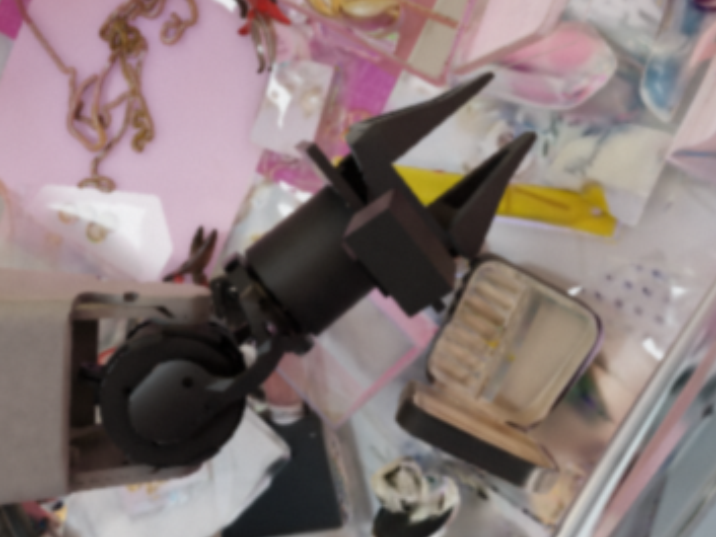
Tell me how far into the scene pixel (179, 155) sits, measured from the camera. I need it in centimeters. Answer in JSON. Answer: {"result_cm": 58.0}
Tell me how far into the scene pixel (147, 124) sits, measured from the camera. I need it in centimeters. Answer in JSON. Answer: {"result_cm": 57.9}
Tell me how far into the scene the pink paper sheet at pixel (199, 84) sits, measured from the camera. I need it in centimeters. Answer in JSON. Answer: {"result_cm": 57.1}
Tell me how far into the scene pixel (224, 381) sits, measured from the camera. I need it in centimeters. Answer in JSON. Answer: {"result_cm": 34.0}
Tell me how far into the scene the yellow plastic strip at pixel (538, 205) sits, measured from the camera. I need it in centimeters. Answer in JSON. Answer: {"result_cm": 52.2}
Tell me how far into the scene the open jewellery case at pixel (497, 365) sits, measured from the camera. I need it in centimeters. Answer in JSON. Answer: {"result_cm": 53.9}
what depth is pixel (481, 392) at
I need it in centimeters. Answer in JSON. Answer: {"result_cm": 52.5}
